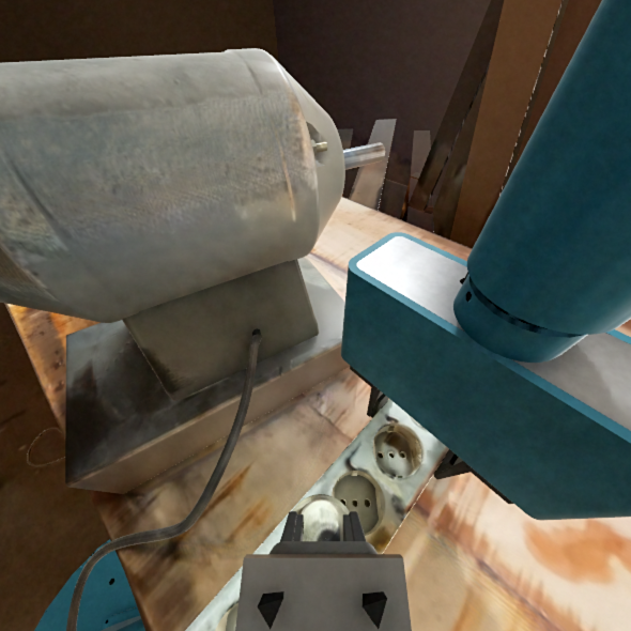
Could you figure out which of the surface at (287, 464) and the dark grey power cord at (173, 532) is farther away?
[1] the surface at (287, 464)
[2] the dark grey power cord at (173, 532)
1
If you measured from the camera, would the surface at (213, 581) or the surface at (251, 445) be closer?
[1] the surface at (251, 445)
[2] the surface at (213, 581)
2
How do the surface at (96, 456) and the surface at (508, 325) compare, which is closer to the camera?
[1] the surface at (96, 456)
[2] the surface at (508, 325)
2
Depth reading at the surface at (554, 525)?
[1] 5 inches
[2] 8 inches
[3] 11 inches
2
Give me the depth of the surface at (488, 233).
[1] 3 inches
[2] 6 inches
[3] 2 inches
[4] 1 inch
1
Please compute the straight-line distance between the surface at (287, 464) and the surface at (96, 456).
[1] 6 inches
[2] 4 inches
1
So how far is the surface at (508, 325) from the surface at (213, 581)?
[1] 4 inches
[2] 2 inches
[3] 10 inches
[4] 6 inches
3
